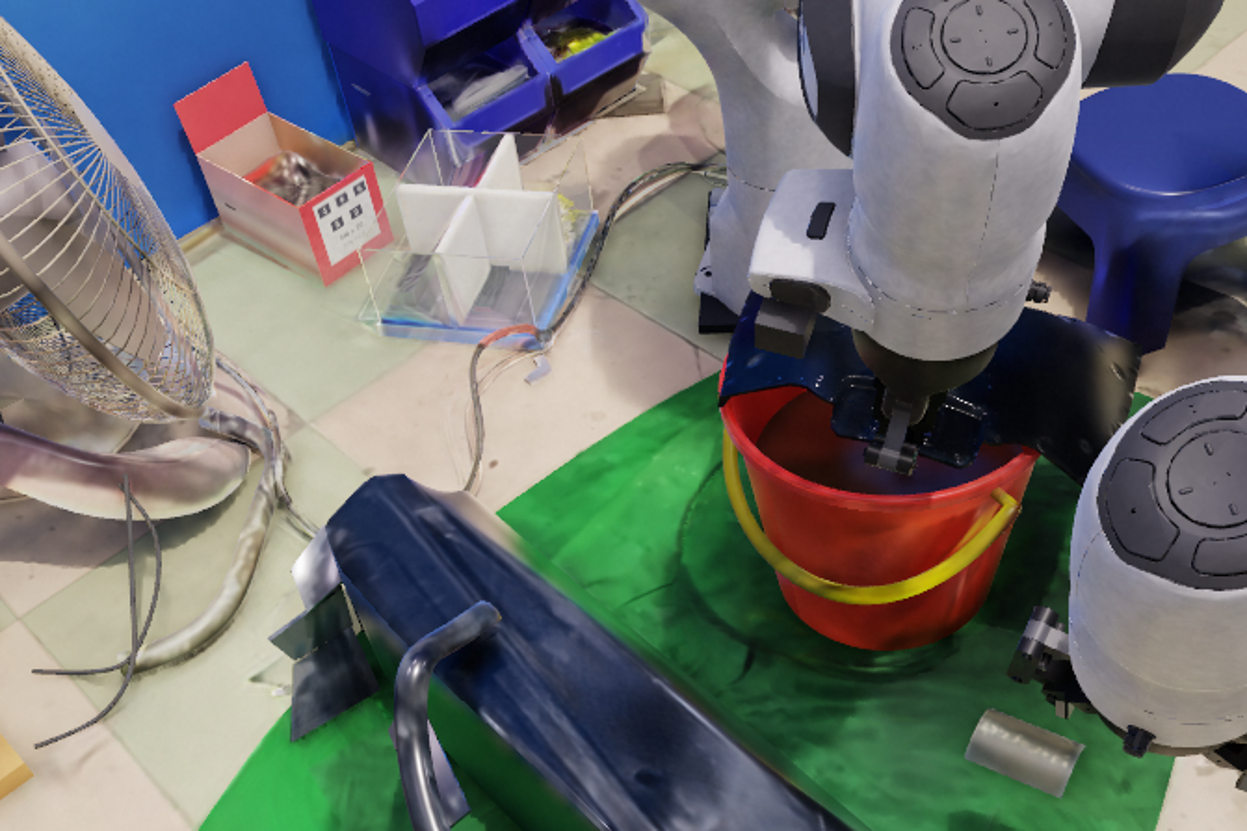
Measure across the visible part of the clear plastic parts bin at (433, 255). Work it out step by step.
Actual size ≈ 22.0 cm
Edge pixels: (366, 232), (590, 242)
Size in the image = sqrt((590 - 366)^2 + (242 - 232)^2) = 224 px
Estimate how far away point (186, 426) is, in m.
1.310
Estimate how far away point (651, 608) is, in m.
1.093
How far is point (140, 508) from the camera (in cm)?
111.2
